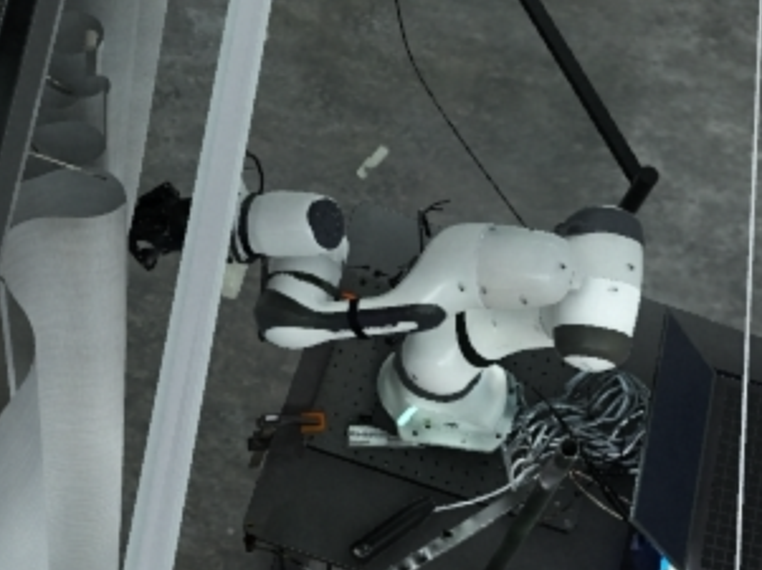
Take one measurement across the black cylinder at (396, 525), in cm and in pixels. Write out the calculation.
Real span ~ 15.6 cm
Edges: (352, 559), (432, 499)
Span in the image = sqrt((432 - 352)**2 + (559 - 499)**2) = 100 px
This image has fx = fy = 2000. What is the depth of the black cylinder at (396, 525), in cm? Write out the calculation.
Distance from the camera = focal length * real span / span in the image = 2000 * 15.6 / 100 = 312.0 cm
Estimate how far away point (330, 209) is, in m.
2.606
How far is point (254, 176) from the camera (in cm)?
442.5
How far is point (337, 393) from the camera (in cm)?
320.1
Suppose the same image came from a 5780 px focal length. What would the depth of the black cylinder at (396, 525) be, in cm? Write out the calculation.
Distance from the camera = focal length * real span / span in the image = 5780 * 15.6 / 100 = 901.7 cm
